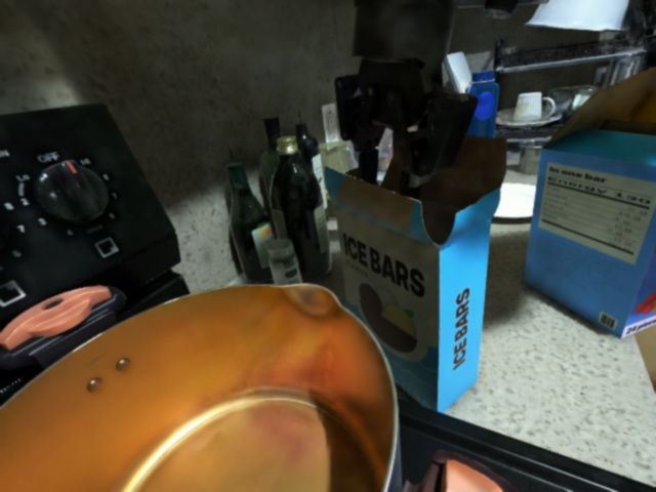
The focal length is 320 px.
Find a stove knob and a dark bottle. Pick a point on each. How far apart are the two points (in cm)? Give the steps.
Stove knob: pixel (56, 185), depth: about 26.2 cm
Dark bottle: pixel (246, 213), depth: about 55.7 cm
Gap across the image: about 7.9 cm
Depth gap = 55.7 - 26.2 = 29.5 cm
Total distance = sqrt(gap across the image^2 + depth gap^2) = sqrt(7.9^2 + 29.5^2) = 30.5 cm
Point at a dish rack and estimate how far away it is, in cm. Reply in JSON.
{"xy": [606, 53], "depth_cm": 108.4}
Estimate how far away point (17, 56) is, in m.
0.331
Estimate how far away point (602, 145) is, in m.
0.363
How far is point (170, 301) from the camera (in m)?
0.257
